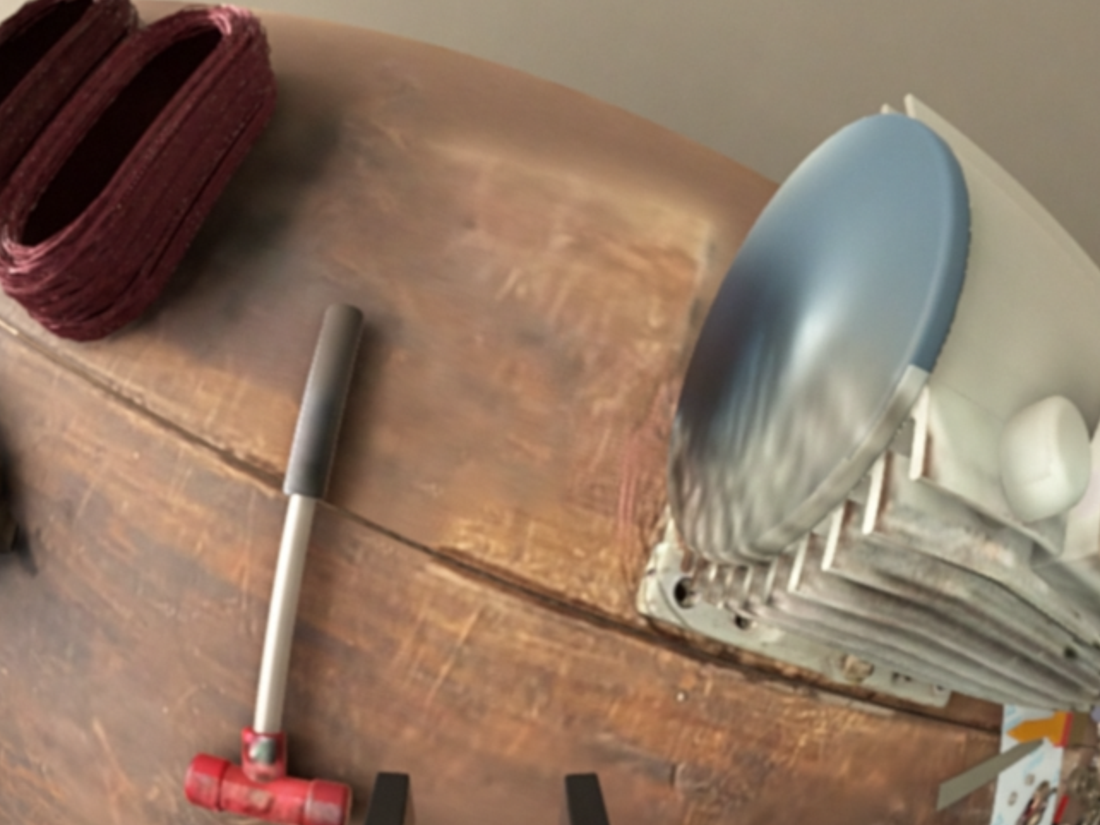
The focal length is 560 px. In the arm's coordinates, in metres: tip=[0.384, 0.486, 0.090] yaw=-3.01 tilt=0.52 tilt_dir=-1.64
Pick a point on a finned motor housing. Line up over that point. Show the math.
Finned motor housing: at (872, 349)
Spot straight below the gripper: (448, 684)
Gap right in the image ≈ 0.127 m
Gap up in the image ≈ 0.119 m
Image right, in the arm's axes = (cos(yaw), sin(yaw)) = (cos(-3.01), sin(-3.01)) = (-0.991, -0.131)
Image up, in the arm's axes = (-sin(yaw), cos(yaw)) = (0.131, -0.991)
Move = gap right × image right + gap up × image up = 0.127 × (-0.991, -0.131) + 0.119 × (0.131, -0.991) = (-0.110, -0.135) m
Target = tip + move = (0.384, 0.486) + (-0.110, -0.135) = (0.274, 0.351) m
Distance to move = √((-0.110)² + (-0.135)²) = 0.174 m
Lined up before the move (within 0.02 m)? 0.174 ≥ 0.02, so no
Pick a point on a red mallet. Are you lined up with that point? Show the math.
Red mallet: at (269, 782)
Spot straight below the gripper: (448, 684)
Gap right in the image ≈ -0.092 m
Gap up in the image ≈ -0.055 m
Image right, in the arm's axes = (cos(yaw), sin(yaw)) = (cos(-3.01), sin(-3.01)) = (-0.991, -0.131)
Image up, in the arm's axes = (-sin(yaw), cos(yaw)) = (0.131, -0.991)
Move = gap right × image right + gap up × image up = -0.092 × (-0.991, -0.131) + (-0.055) × (0.131, -0.991) = (0.084, 0.067) m
Target = tip + move = (0.384, 0.486) + (0.084, 0.067) = (0.468, 0.553) m
Distance to move = √(0.084² + 0.067²) = 0.107 m
Lined up (within 0.02 m)? 0.107 ≥ 0.02, so no
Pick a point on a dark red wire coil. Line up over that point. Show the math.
Dark red wire coil: at (115, 246)
Spot straight below the gripper: (448, 684)
Gap right in the image ≈ -0.201 m
Gap up in the image ≈ 0.224 m
Image right, in the arm's axes = (cos(yaw), sin(yaw)) = (cos(-3.01), sin(-3.01)) = (-0.991, -0.131)
Image up, in the arm's axes = (-sin(yaw), cos(yaw)) = (0.131, -0.991)
Move = gap right × image right + gap up × image up = -0.201 × (-0.991, -0.131) + 0.224 × (0.131, -0.991) = (0.229, -0.196) m
Target = tip + move = (0.384, 0.486) + (0.229, -0.196) = (0.613, 0.290) m
Distance to move = √(0.229² + (-0.196)²) = 0.301 m
Lined up before the move (within 0.02 m)? 0.301 ≥ 0.02, so no
